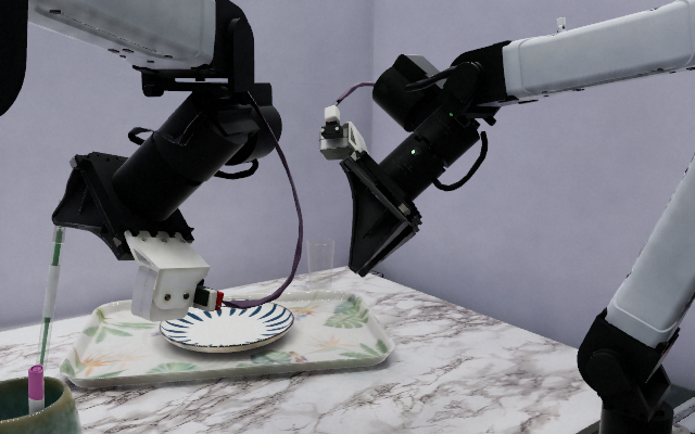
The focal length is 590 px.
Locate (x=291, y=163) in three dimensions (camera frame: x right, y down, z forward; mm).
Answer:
(-116, -111, 1230)

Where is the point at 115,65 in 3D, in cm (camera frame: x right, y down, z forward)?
(-38.9, -25.4, 99.9)

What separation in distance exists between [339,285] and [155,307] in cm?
75.5

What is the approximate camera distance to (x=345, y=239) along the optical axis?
1.346 m

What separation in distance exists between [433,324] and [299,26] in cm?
64.2

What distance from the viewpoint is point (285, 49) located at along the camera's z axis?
3.870ft

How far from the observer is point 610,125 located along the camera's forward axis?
90.4 centimetres

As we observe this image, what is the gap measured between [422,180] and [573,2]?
1.614 feet

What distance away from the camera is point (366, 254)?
640mm

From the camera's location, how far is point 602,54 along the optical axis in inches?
20.87

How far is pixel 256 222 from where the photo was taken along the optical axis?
1204mm

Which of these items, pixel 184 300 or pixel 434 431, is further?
pixel 434 431

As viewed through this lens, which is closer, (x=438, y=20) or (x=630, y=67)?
(x=630, y=67)

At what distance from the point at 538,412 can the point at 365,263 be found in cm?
29.1

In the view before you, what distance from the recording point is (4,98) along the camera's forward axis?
0.800 ft

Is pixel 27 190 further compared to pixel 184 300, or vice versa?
pixel 27 190

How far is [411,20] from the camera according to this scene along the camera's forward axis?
1208 mm
